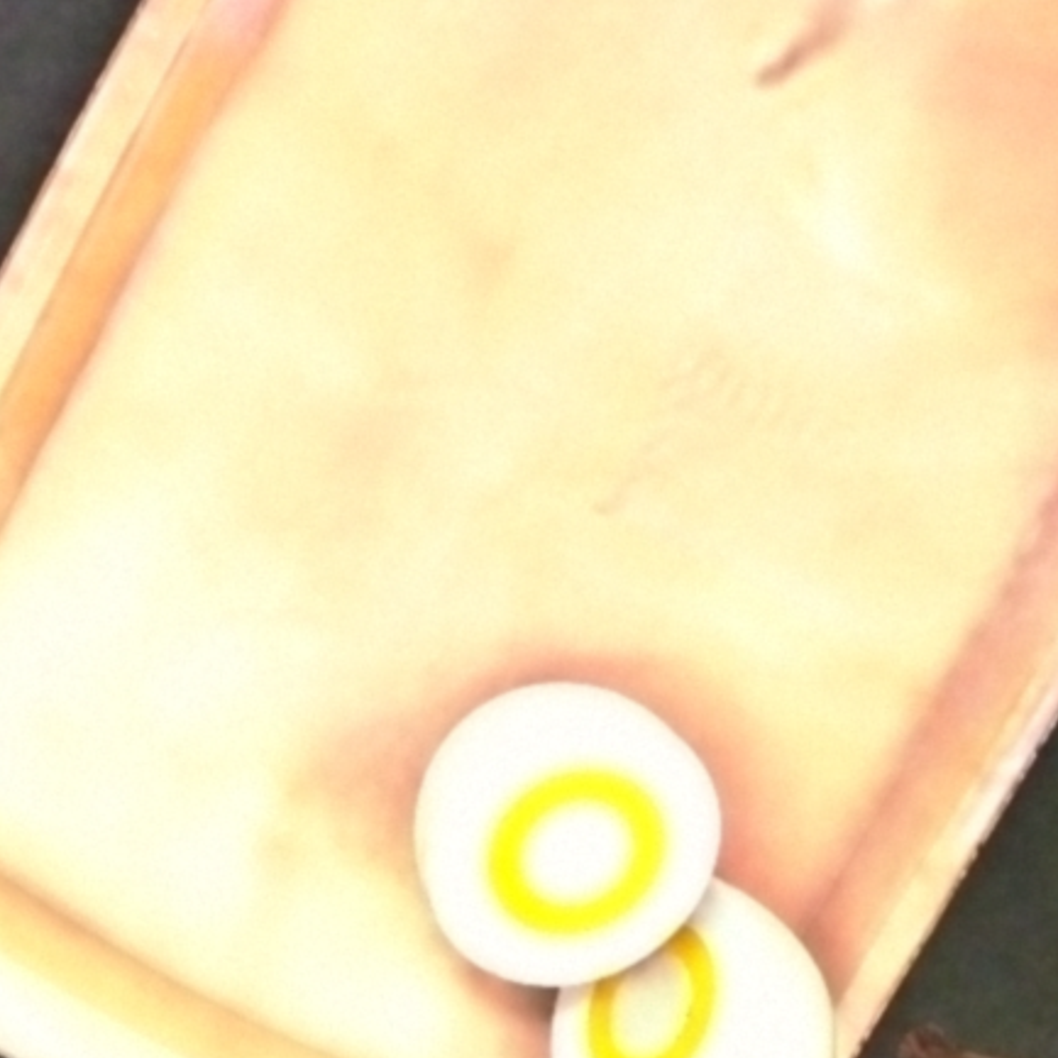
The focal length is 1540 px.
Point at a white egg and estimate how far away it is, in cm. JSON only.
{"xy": [543, 885], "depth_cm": 19.4}
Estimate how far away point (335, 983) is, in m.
0.22
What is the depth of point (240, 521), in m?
0.21
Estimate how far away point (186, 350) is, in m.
0.20
